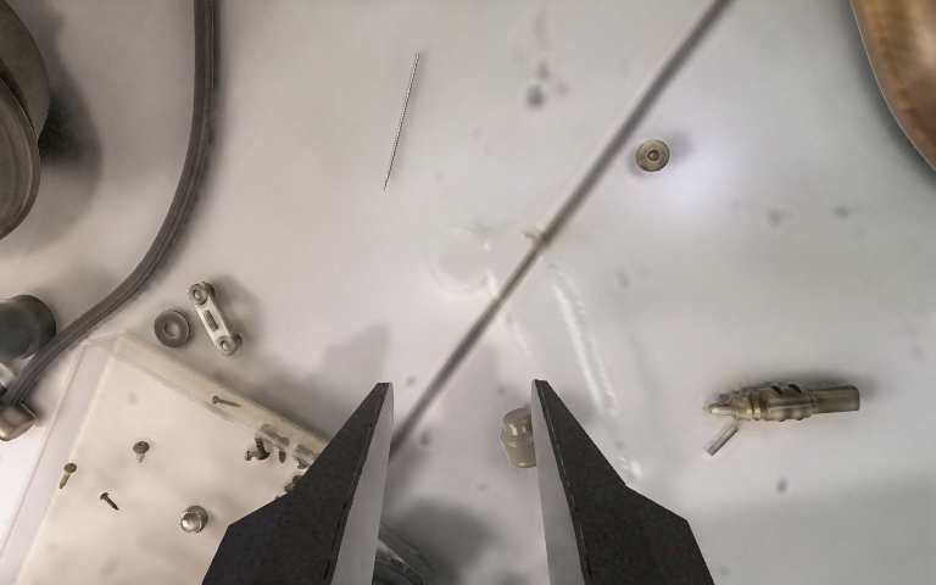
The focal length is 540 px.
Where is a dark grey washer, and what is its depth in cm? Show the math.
Pixel: (173, 343)
Endpoints: (162, 313), (182, 344)
Size in pixels = sqrt((182 - 162)^2 + (344 - 313)^2) = 37 px
Real size ≈ 1.1 cm
Depth = focal length * real size / size in pixels = 540 * 1.1 / 37 = 16.1 cm
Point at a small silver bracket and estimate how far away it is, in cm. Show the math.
Pixel: (205, 310)
Endpoints: (196, 284), (234, 353)
Size in pixels = sqrt((234 - 196)^2 + (353 - 284)^2) = 79 px
Real size ≈ 2.3 cm
Depth = focal length * real size / size in pixels = 540 * 2.3 / 79 = 15.7 cm
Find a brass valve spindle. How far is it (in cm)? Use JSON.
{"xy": [759, 408], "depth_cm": 13.8}
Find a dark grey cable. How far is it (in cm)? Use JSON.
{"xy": [191, 183], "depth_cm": 15.1}
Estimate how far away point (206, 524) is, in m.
0.17
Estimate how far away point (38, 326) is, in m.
0.16
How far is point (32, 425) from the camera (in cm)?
17.4
